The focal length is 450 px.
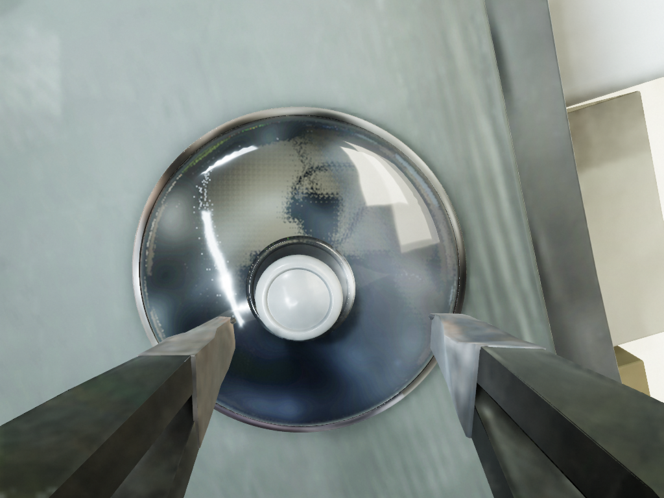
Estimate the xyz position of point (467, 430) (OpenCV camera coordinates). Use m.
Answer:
(0.032, 0.042, 0.104)

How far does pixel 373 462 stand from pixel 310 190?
0.374 ft

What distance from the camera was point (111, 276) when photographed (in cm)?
16.7

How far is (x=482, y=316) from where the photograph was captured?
17.2 cm

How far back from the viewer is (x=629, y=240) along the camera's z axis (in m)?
0.577

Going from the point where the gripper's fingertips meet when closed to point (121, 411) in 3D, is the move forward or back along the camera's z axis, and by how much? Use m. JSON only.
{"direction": "back", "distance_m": 0.052}

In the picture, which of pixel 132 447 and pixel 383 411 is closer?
pixel 132 447

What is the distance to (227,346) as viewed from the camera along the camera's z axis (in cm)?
11.9

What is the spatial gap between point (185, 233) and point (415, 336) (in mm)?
88

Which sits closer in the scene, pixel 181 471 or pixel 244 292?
pixel 181 471

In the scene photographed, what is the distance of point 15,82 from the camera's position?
155 mm

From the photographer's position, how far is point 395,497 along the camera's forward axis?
18.5cm

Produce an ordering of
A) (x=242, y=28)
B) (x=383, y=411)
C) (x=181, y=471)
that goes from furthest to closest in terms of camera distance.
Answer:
(x=383, y=411) → (x=242, y=28) → (x=181, y=471)

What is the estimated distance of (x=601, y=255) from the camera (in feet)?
1.901

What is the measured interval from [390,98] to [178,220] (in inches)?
3.33

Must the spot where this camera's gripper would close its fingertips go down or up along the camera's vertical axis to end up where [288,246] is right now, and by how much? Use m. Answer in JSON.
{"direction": "up", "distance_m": 0.020}

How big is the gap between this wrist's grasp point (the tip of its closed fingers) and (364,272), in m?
0.033

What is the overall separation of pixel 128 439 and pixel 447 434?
14.3 centimetres

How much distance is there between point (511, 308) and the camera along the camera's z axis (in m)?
0.172

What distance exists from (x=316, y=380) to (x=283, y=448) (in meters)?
0.041

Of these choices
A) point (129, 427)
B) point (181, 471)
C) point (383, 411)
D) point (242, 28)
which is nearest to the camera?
point (129, 427)

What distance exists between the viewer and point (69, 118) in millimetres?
157

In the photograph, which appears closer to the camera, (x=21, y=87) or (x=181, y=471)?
(x=181, y=471)

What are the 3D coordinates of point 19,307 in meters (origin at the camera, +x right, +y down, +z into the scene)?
(-0.118, 0.022, 0.169)

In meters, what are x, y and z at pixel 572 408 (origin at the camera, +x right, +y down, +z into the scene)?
(0.038, 0.025, 0.071)

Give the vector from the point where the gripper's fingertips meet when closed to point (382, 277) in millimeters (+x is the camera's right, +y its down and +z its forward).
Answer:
(17, -10, 30)

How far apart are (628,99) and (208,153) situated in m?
0.584
